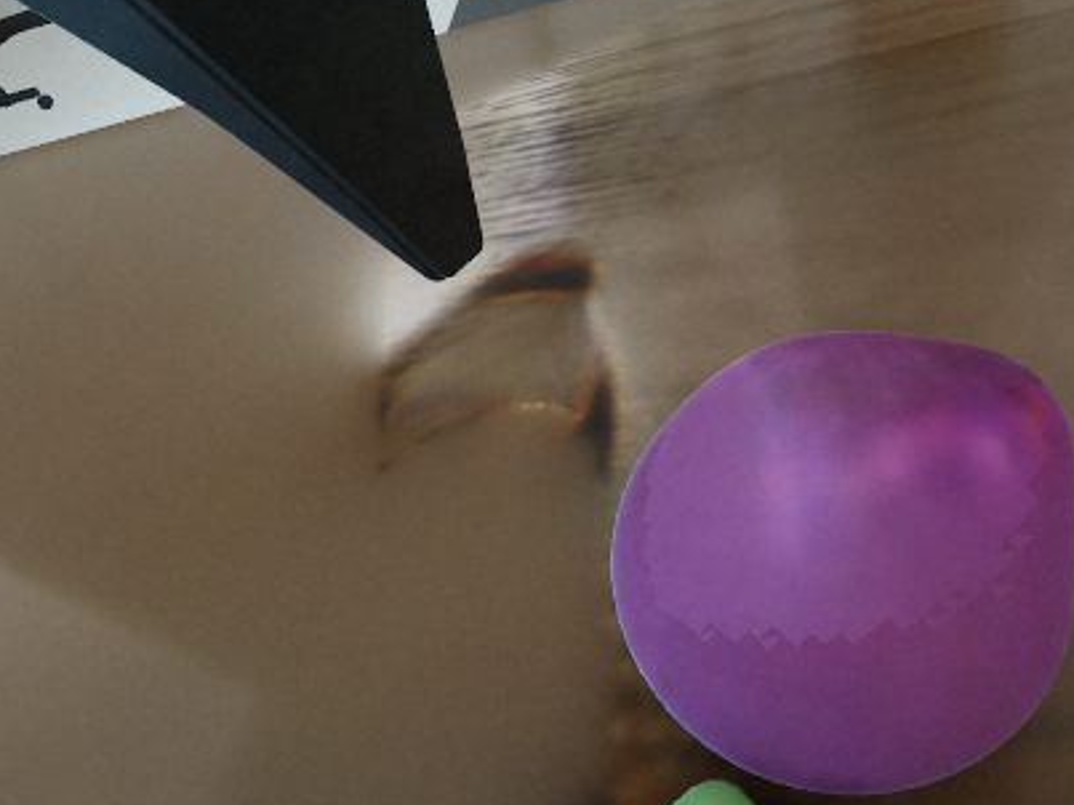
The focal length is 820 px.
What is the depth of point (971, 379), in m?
0.083
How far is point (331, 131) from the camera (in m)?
0.080
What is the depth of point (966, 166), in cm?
17.9
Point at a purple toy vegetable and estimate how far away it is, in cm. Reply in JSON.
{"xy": [915, 609], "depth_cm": 7.6}
